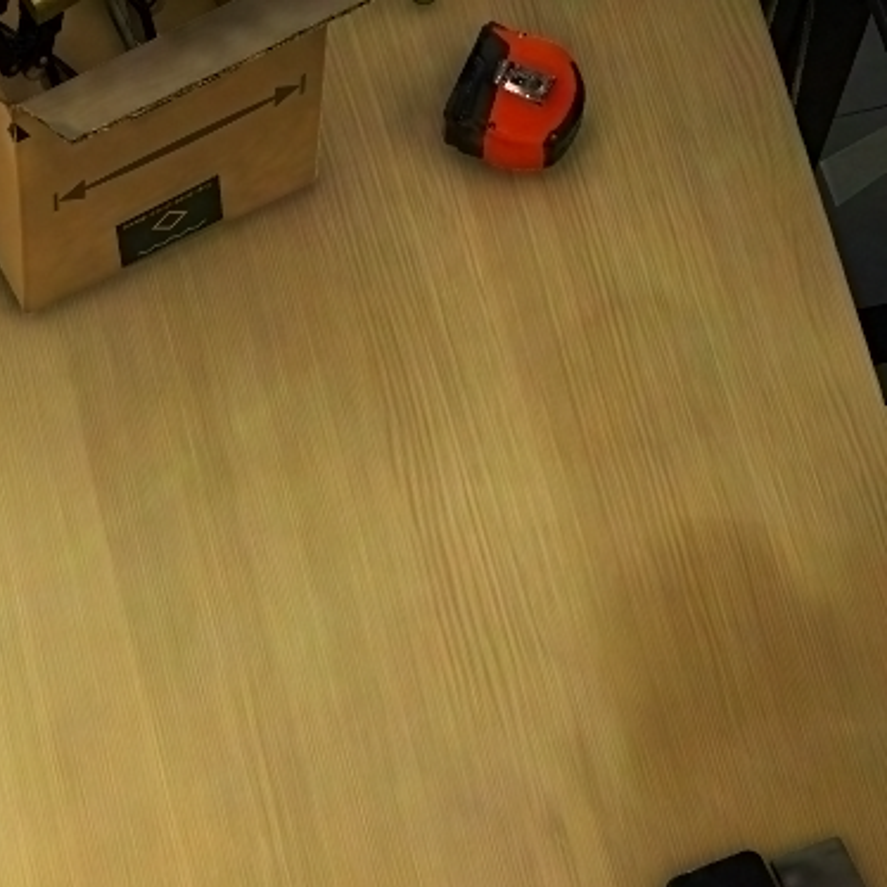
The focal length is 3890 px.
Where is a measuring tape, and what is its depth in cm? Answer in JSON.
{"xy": [527, 124], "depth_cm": 239.0}
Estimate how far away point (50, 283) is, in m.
2.37
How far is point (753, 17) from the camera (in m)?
2.46
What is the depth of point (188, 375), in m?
2.38
